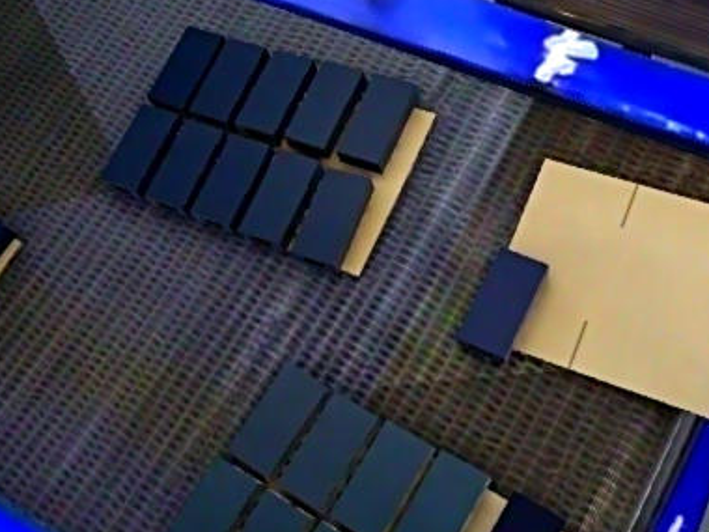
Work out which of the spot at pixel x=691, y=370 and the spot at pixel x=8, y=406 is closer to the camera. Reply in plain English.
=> Looks like the spot at pixel x=691, y=370.
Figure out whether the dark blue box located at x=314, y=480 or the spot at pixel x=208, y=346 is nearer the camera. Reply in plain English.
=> Going with the dark blue box located at x=314, y=480.
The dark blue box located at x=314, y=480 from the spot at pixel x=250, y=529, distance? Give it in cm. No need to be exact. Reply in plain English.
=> Straight line: 11 centimetres.
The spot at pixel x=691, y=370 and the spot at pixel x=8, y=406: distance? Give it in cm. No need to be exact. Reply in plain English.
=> They're about 105 centimetres apart.
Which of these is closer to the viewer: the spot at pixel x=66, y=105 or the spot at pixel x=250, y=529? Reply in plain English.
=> The spot at pixel x=250, y=529 is in front.
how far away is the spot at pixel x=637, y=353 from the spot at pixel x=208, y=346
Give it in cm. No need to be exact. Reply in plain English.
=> I'd say 65 centimetres.
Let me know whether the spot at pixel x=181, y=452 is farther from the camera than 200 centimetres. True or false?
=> false
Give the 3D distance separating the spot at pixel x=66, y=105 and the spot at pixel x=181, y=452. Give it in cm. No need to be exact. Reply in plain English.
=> Roughly 70 centimetres in a straight line.
